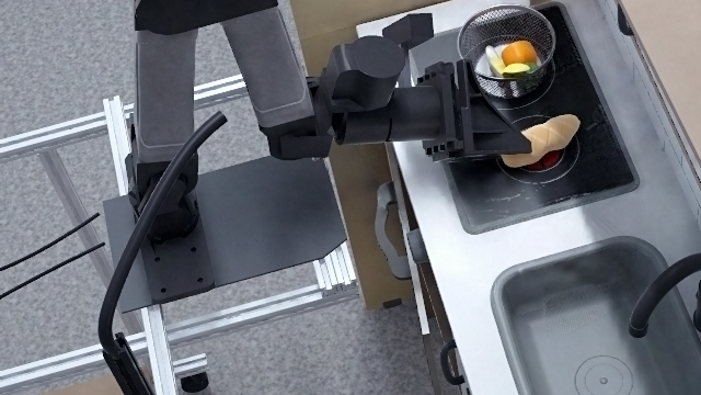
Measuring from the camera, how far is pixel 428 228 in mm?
1664

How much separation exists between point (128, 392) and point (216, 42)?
145.2cm

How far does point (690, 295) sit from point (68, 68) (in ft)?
4.925

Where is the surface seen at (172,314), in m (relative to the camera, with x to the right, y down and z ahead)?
(-0.280, 0.183, 2.454)

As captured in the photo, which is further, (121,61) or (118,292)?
(121,61)

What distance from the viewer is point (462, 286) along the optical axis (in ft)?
5.307

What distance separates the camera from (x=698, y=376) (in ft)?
5.022

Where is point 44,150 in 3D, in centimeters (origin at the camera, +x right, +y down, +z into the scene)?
(-36.0, -5.5, 183.8)

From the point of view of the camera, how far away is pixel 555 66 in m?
1.758

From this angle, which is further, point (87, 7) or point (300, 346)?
point (87, 7)

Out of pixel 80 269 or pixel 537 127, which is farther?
pixel 80 269

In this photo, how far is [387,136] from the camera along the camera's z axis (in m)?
1.608

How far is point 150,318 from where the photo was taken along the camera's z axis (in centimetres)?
165.0

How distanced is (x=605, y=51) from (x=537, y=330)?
340 millimetres

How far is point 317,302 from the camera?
165.5cm

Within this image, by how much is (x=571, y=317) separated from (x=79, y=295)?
1.078m

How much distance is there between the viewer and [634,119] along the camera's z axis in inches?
67.23
